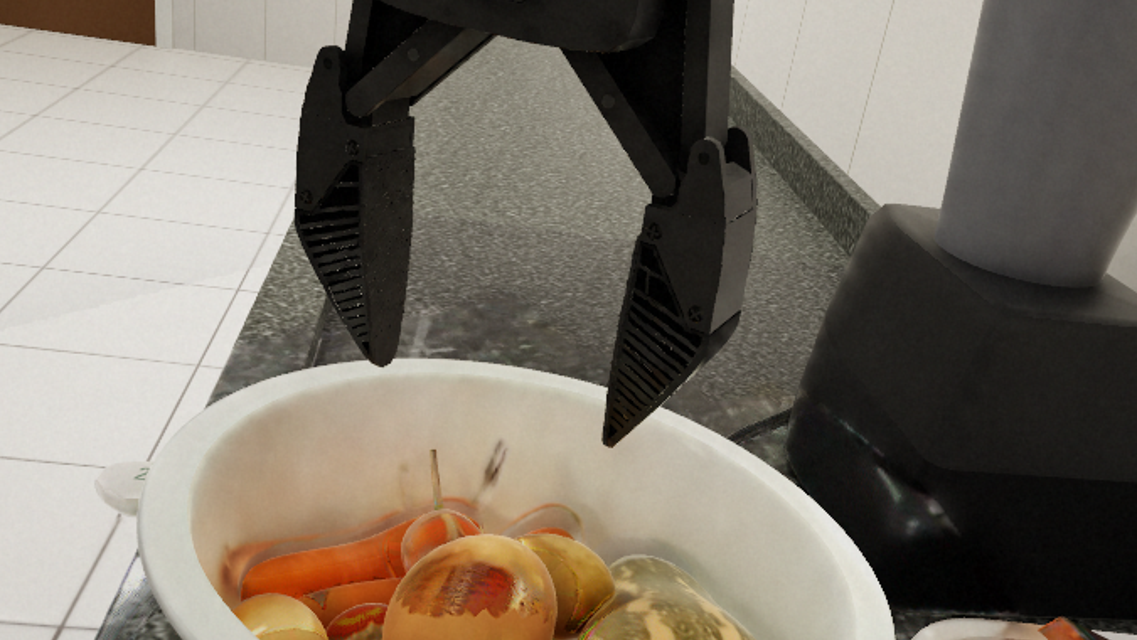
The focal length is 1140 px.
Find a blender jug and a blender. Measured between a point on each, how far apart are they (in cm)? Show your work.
Blender jug: at (1090, 73), depth ≈ 50.9 cm
Blender: at (981, 477), depth ≈ 53.5 cm
Gap in the image plane ≈ 18.5 cm
Depth gap = 53.5 - 50.9 = 2.6 cm
Distance = √(gap in the image plane² + depth gap²) = √(18.5² + 2.6²) = 18.7 cm
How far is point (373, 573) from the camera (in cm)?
46.3
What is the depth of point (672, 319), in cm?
31.1
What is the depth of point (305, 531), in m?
0.468
